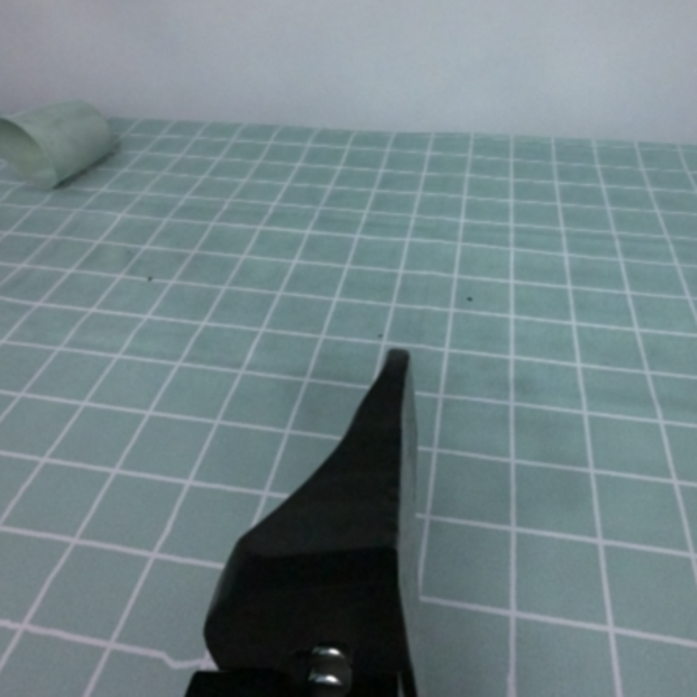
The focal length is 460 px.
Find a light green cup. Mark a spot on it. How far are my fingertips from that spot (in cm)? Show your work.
Where the fingertips would meet: pixel (605, 363), depth ~ 12.0 cm
Light green cup: pixel (56, 147), depth ~ 45.4 cm
Ahead = object depth - fingertip depth = 45.4 - 12.0 = 33.4 cm
Right of the fingertips ~ -40.2 cm
Down from the fingertips ~ -16.5 cm
Total distance = sqrt(ahead**2 + right**2 + down**2) = sqrt(33.4**2 + (-40.2)**2 + (-16.5)**2) = 54.8 cm
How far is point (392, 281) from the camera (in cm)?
38.5
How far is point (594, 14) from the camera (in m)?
0.454
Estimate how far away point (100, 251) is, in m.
0.414
